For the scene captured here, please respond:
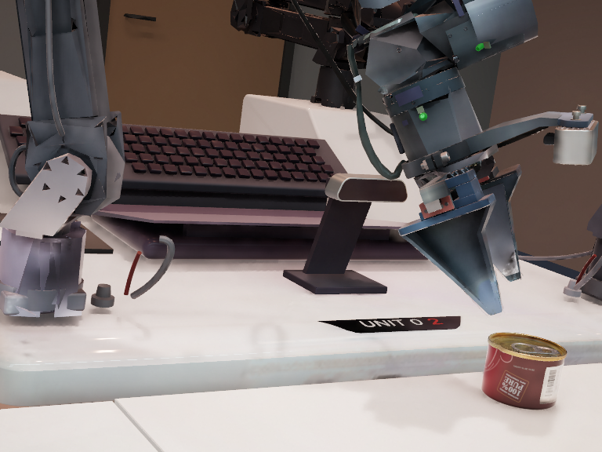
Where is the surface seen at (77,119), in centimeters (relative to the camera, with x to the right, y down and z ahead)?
(-15.5, -7.4, 66.6)

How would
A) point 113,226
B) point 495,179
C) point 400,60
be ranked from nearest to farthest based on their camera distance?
point 400,60 < point 495,179 < point 113,226

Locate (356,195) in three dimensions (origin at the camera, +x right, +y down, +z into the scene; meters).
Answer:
(0.050, -0.027, 0.869)

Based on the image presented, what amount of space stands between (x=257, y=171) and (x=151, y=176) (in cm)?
14.0

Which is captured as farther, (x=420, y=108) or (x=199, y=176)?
(x=199, y=176)

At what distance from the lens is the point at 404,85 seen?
64.5 centimetres

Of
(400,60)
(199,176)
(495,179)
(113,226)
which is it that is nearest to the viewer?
(400,60)

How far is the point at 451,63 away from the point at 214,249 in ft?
1.257

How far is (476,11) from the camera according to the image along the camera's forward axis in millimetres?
626

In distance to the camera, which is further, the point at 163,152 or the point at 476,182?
the point at 163,152

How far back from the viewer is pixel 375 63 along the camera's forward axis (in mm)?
653

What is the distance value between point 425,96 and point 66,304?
296 mm

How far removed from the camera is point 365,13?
1393 mm

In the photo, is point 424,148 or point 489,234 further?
point 489,234

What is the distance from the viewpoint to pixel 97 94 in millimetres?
672

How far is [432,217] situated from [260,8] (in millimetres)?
1095

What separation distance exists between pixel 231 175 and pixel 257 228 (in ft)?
0.580

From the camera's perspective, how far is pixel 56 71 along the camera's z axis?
658 millimetres

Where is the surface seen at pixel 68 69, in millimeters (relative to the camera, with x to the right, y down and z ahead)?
(-159, -107, 657)

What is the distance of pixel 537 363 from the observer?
25.32 inches

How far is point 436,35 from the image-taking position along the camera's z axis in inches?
24.91

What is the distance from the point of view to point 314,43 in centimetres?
150.2

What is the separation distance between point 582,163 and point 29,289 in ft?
1.267
